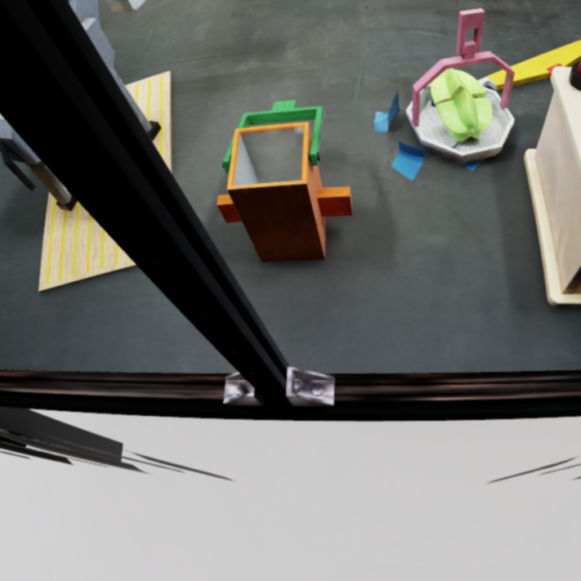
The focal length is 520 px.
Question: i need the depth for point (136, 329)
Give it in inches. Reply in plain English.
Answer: In camera coordinates, point (136, 329) has a depth of 16.4 in.

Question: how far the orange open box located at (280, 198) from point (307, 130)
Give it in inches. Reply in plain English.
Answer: A straight line from the orange open box located at (280, 198) to point (307, 130) would be 2.0 in long.

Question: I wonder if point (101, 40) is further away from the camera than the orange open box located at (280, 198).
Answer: yes

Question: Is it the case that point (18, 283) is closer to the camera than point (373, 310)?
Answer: no

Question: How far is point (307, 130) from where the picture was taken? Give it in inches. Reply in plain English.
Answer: The z-distance from the camera to point (307, 130) is 13.4 in.

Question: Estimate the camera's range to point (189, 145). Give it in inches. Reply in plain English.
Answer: Seen from the camera, point (189, 145) lies at a depth of 19.4 in.

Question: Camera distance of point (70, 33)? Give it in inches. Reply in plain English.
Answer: Judging by eye, point (70, 33) is 3.9 in from the camera.

